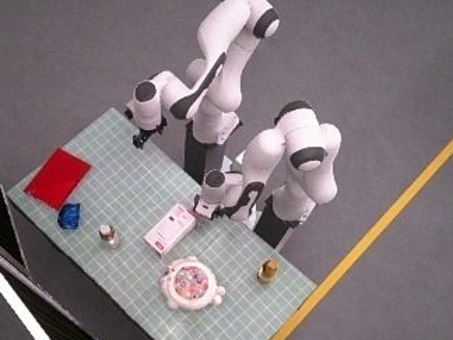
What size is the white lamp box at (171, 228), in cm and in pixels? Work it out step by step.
Physical span: about 21.4 cm
Endpoints: (152, 248), (189, 211)
Apparent span = sqrt((189 - 152)^2 + (248 - 211)^2) = 52 px
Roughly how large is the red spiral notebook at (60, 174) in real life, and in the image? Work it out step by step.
Physical span: about 25.3 cm
Endpoints: (39, 202), (74, 156)
Apparent span = sqrt((74 - 39)^2 + (202 - 156)^2) = 58 px
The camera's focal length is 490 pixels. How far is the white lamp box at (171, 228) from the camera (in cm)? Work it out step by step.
Distance = focal length * physical span / apparent span = 490 * 21.4 / 52 = 201.7 cm
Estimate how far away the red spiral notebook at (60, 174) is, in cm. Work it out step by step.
Distance = focal length * physical span / apparent span = 490 * 25.3 / 58 = 213.7 cm
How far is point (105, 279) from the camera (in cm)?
197.7
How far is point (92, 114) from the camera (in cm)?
301.8
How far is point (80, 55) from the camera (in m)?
3.164
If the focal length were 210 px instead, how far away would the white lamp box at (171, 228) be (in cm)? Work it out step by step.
Distance = focal length * physical span / apparent span = 210 * 21.4 / 52 = 86.4 cm
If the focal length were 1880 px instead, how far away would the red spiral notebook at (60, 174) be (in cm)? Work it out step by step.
Distance = focal length * physical span / apparent span = 1880 * 25.3 / 58 = 820.1 cm
